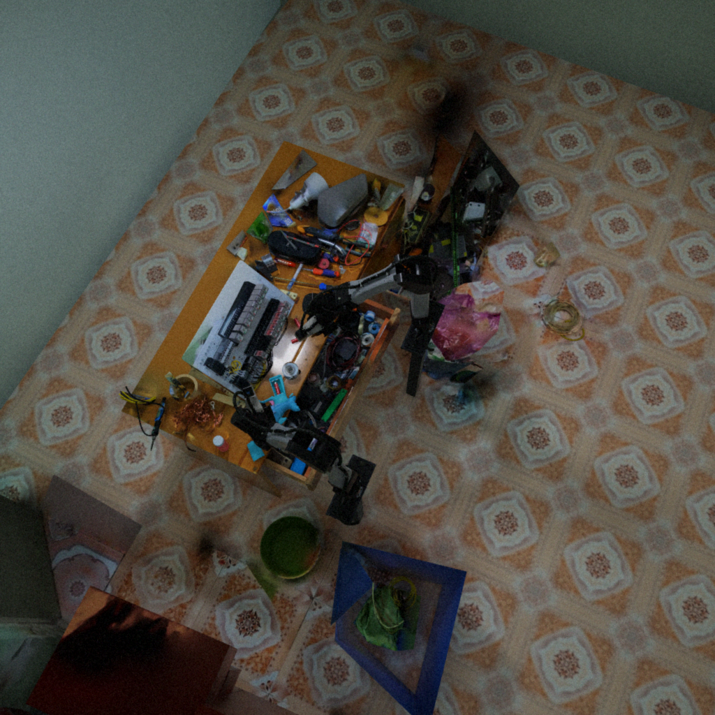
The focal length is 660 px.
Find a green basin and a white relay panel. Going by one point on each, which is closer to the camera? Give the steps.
Green basin: at (292, 543), depth ≈ 274.9 cm
White relay panel: at (227, 345), depth ≈ 211.2 cm
Comparison: 211.2 < 274.9
Closer to the camera: white relay panel
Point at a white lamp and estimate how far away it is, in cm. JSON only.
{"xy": [302, 195], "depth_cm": 241.5}
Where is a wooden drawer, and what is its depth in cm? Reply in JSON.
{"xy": [357, 382], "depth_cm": 228.4}
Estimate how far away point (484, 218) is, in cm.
316.7
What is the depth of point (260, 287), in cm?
216.0
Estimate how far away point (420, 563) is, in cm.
236.7
